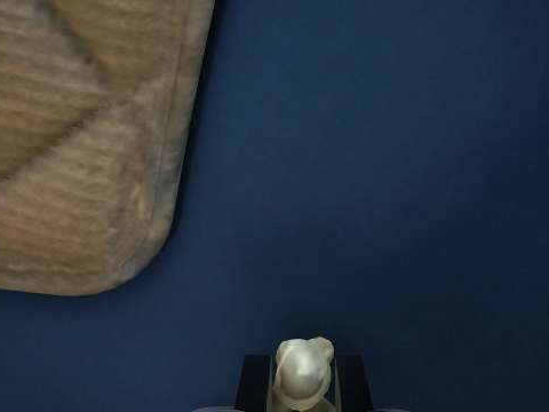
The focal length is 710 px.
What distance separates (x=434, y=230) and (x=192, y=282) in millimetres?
70

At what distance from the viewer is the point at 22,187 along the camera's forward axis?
0.19 m

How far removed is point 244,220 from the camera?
0.643ft

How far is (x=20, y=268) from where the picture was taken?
19.8 cm

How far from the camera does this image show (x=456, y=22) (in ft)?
0.56

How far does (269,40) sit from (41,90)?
5.6 cm

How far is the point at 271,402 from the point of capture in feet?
0.61

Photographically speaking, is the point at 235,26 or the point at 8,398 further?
the point at 8,398

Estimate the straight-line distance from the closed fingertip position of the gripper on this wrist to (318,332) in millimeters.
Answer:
24

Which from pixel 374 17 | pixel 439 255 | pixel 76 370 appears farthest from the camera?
pixel 76 370

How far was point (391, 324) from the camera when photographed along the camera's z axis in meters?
0.21

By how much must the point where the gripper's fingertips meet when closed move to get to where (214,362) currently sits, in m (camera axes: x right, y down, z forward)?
(-0.026, -0.002, 0.026)

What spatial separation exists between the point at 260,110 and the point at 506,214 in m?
0.07

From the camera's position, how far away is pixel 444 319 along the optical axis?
0.21m

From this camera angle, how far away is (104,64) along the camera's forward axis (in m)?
0.17

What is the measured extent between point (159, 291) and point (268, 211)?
41 millimetres

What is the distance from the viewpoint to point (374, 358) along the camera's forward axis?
21.2 centimetres

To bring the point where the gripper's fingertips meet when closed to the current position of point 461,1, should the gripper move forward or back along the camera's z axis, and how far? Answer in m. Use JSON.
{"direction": "back", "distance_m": 0.019}

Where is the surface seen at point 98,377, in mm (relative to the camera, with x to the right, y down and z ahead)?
(-54, 52, 220)

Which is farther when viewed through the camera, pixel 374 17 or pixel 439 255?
pixel 439 255

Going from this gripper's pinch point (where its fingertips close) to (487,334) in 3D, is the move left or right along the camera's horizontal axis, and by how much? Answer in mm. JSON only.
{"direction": "right", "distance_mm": 55}

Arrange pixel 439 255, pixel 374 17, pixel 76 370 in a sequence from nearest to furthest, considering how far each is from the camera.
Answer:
pixel 374 17
pixel 439 255
pixel 76 370

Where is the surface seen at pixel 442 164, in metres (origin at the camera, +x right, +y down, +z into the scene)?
(0.044, -0.011, 0.186)

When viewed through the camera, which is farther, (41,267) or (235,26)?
(41,267)

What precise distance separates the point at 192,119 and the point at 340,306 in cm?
6.8

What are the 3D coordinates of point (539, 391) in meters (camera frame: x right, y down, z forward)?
(0.081, 0.057, 0.214)

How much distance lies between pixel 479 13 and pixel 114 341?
0.14 m
